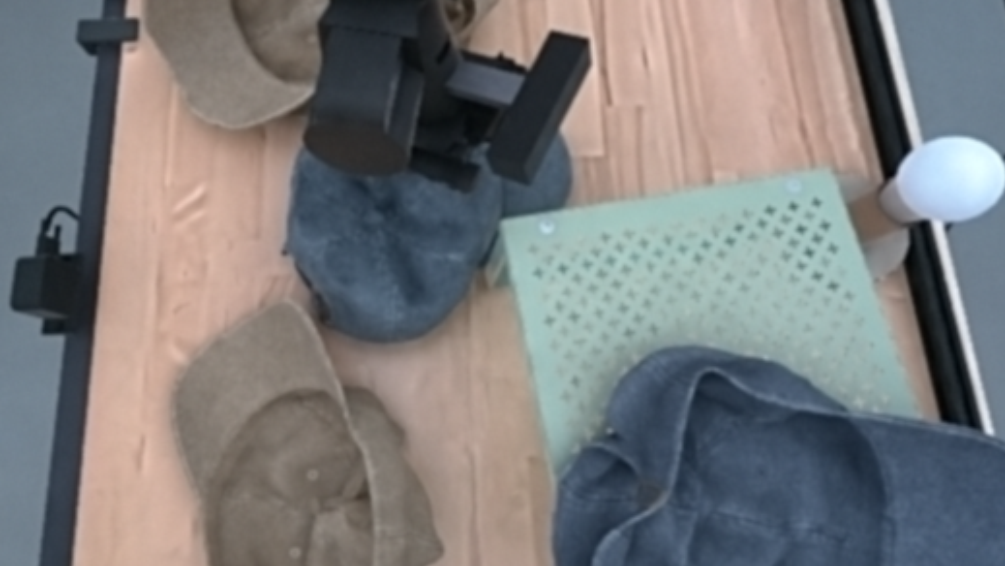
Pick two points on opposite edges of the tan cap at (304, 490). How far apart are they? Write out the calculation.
True span ~ 17.5 cm
Endpoints: (205, 552), (403, 430)
Span in the image = sqrt((403 - 205)**2 + (552 - 430)**2) = 233 px
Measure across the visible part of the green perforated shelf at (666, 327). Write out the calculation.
True span ~ 22.9 cm
Endpoints: (526, 358), (873, 283)
Span in the image = sqrt((873 - 526)**2 + (358 - 283)**2) = 355 px
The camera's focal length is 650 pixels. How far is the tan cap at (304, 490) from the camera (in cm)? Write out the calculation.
Distance = focal length * true span / span in the image = 650 * 17.5 / 233 = 48.8 cm
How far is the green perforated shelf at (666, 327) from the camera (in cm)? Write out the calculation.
Distance = focal length * true span / span in the image = 650 * 22.9 / 355 = 41.9 cm
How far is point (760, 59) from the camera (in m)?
0.633
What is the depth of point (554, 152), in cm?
56.2
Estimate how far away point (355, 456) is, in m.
0.543
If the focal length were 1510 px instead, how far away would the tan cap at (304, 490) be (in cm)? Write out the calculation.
Distance = focal length * true span / span in the image = 1510 * 17.5 / 233 = 113.4 cm
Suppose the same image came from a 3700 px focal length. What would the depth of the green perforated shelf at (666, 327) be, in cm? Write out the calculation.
Distance = focal length * true span / span in the image = 3700 * 22.9 / 355 = 238.7 cm
